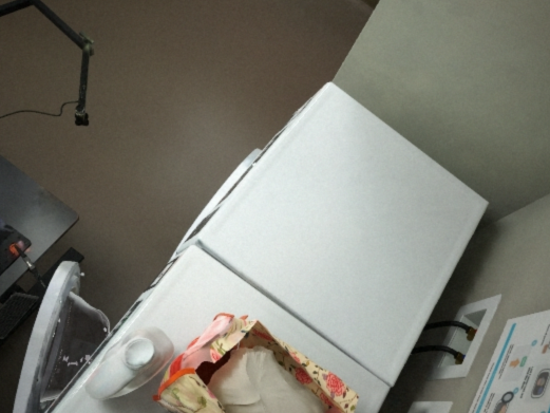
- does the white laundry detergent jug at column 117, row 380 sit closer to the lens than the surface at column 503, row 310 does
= yes
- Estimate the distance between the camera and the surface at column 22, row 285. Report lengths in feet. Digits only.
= 7.4
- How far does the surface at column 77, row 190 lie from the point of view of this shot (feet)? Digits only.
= 8.1
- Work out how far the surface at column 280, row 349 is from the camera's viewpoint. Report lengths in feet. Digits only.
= 4.0
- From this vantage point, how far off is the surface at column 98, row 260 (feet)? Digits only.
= 7.8
